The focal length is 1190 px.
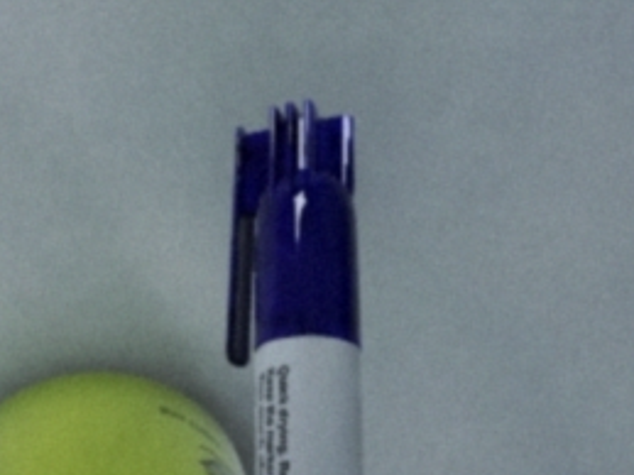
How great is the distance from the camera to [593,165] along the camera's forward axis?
1.061 feet

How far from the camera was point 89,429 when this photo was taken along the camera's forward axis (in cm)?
27.6

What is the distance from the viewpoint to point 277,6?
0.963 feet

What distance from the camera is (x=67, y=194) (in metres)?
0.30

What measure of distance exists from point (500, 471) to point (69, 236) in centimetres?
14.2

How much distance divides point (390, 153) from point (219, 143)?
0.04 meters

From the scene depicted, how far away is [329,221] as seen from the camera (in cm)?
17.1

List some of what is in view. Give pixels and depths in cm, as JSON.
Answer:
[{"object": "white marker", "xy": [309, 449], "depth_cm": 15.7}]

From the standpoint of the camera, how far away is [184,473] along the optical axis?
26.7 centimetres

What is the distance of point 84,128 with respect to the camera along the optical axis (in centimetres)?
29.2

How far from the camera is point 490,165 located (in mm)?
317

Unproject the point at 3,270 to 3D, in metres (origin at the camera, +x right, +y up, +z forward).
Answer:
(-0.079, -0.008, 0.298)

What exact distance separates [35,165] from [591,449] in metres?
0.18

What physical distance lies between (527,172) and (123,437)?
12.8 centimetres

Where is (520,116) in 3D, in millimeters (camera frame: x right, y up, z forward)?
(54, 32, 315)
